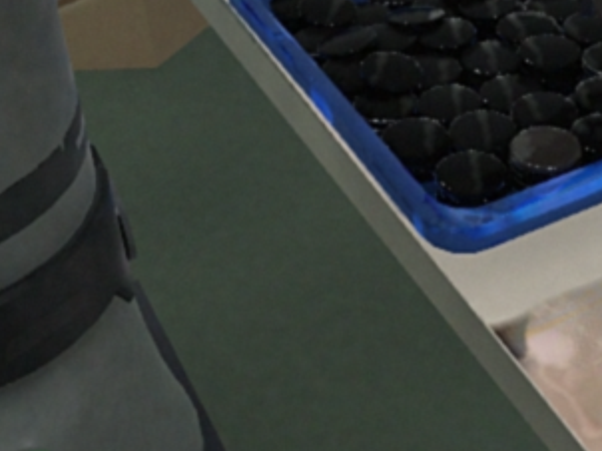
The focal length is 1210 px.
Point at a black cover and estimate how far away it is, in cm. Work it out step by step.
Location: (389, 36)
Opposite edges: (377, 38), (416, 38)
Apparent span = 416 − 377 = 39 px
Physical span ≈ 2.4 cm
Distance from the camera = focal length × physical span ÷ apparent span = 1210 × 2.4 ÷ 39 = 74.5 cm
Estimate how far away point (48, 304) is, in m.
0.39
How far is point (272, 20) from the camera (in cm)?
71.7
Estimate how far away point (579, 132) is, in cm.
64.1
